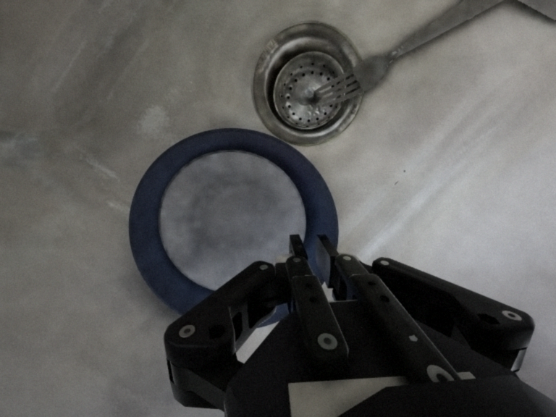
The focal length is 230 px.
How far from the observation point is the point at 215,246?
24.3cm

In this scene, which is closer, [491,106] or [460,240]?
[460,240]

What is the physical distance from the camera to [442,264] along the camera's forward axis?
188mm

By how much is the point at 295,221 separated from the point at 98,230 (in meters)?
0.189

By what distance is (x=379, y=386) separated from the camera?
0.190ft

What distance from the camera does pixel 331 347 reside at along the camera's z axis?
6.3 cm

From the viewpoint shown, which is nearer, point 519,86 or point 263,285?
point 263,285

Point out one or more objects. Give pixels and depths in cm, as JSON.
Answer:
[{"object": "large fork", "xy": [466, 10], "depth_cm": 20.2}]

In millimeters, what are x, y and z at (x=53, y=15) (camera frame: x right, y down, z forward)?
(-174, -150, 175)

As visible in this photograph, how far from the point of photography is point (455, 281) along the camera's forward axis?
0.172 metres

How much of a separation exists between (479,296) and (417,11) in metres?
0.254

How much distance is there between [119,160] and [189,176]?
0.298 ft

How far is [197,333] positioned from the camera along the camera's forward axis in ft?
0.244

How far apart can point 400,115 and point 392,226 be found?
4.55 inches

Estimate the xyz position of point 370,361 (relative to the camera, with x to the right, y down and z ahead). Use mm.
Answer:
(27, 45, 66)

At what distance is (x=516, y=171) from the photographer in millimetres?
190

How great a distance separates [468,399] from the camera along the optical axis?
0.111ft

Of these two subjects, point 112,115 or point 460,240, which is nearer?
point 460,240
